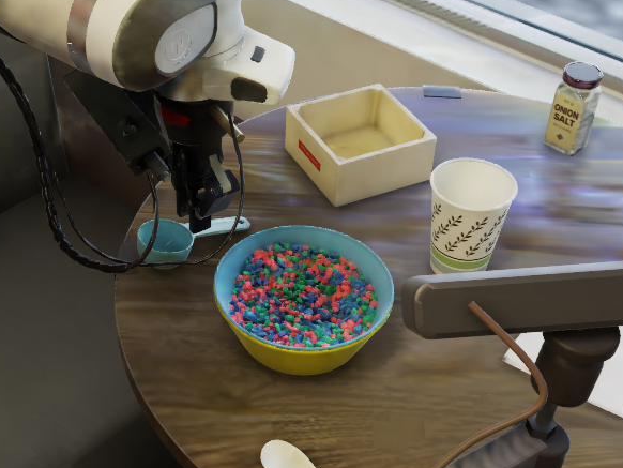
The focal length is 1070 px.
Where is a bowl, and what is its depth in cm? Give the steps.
Location: (236, 258)
Opposite edges: (214, 288), (393, 288)
Size in the image = 393 − 214 = 179 px
True size ≈ 17.5 cm
Distance = focal length × true size ÷ size in the image = 1070 × 17.5 ÷ 179 = 104.6 cm
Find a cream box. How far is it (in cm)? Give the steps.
Location: (366, 160)
Opposite edges: (295, 160), (426, 127)
Size in the image = √((426 − 295)² + (160 − 127)²) = 135 px
True size ≈ 16.1 cm
Distance = focal length × true size ÷ size in the image = 1070 × 16.1 ÷ 135 = 127.6 cm
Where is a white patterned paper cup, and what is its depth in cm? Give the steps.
Location: (467, 223)
Opposite edges: (431, 216), (506, 216)
Size in the image = 506 − 431 = 75 px
True size ≈ 7.5 cm
Distance = focal length × true size ÷ size in the image = 1070 × 7.5 ÷ 75 = 107.0 cm
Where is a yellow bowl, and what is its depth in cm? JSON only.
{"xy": [298, 361], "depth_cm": 99.8}
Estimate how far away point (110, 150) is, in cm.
217.3
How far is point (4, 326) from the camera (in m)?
1.96
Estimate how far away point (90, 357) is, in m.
1.90
